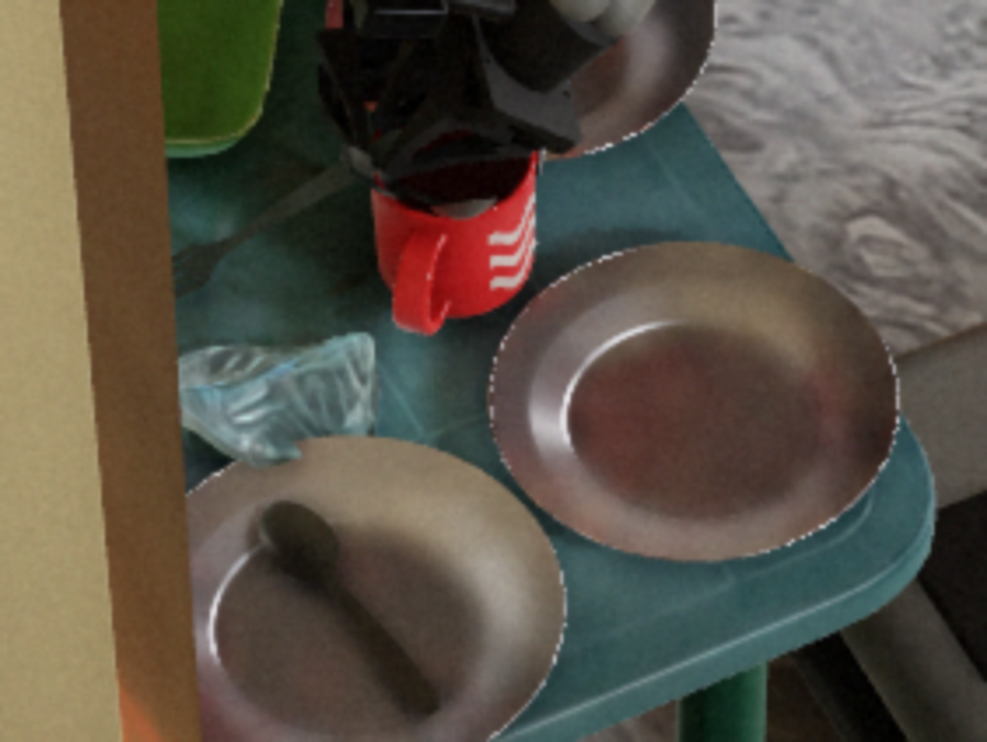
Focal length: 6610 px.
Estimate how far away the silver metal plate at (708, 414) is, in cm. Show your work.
Real size ≈ 21.0 cm
Edges: (487, 402), (899, 402)
Size in pixels = 899 - 487 = 412 px
Depth = focal length × real size / size in pixels = 6610 × 21.0 / 412 = 336.9 cm
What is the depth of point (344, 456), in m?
3.367
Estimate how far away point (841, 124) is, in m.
4.416
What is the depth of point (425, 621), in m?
3.317
